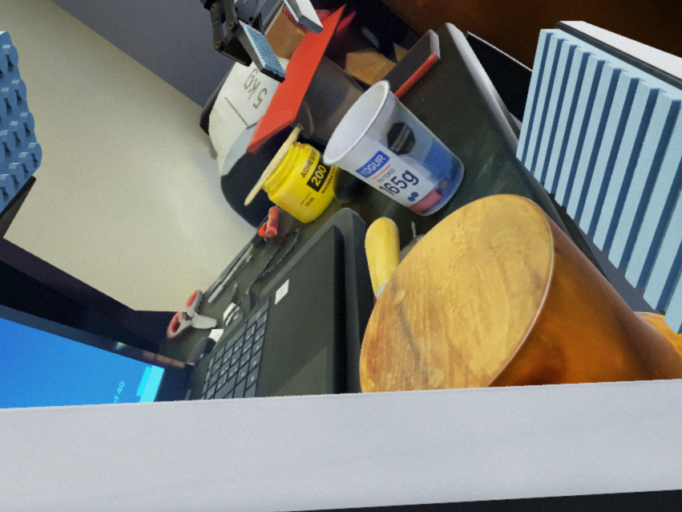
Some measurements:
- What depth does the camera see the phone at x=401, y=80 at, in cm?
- 66.9 centimetres
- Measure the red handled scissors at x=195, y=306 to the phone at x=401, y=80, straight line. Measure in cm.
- 47.6 centimetres
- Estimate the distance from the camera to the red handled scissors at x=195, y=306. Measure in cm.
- 91.7 centimetres
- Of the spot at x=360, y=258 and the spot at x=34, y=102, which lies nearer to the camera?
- The spot at x=360, y=258
